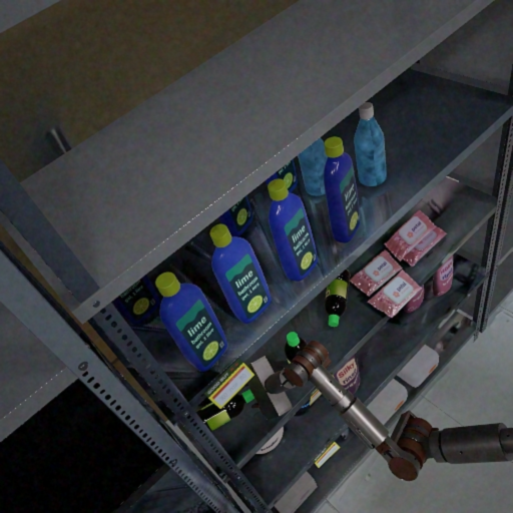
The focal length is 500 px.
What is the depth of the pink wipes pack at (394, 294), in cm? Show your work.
Real size: about 8.3 cm
Endpoints: (385, 285), (404, 304)
Size in pixels = sqrt((404 - 385)^2 + (304 - 285)^2) = 27 px
Depth = focal length * real size / size in pixels = 500 * 8.3 / 27 = 153.7 cm
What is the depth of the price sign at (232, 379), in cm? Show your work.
Real size: about 10.0 cm
Endpoints: (212, 400), (246, 366)
Size in pixels = sqrt((246 - 212)^2 + (400 - 366)^2) = 48 px
Depth = focal length * real size / size in pixels = 500 * 10.0 / 48 = 104.2 cm
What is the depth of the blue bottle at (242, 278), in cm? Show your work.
Real size: about 9.5 cm
Endpoints: (221, 289), (261, 270)
Size in pixels = sqrt((261 - 221)^2 + (289 - 270)^2) = 44 px
Depth = focal length * real size / size in pixels = 500 * 9.5 / 44 = 108.0 cm
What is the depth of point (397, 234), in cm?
161.3
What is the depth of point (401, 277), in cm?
154.2
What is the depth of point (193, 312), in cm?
94.7
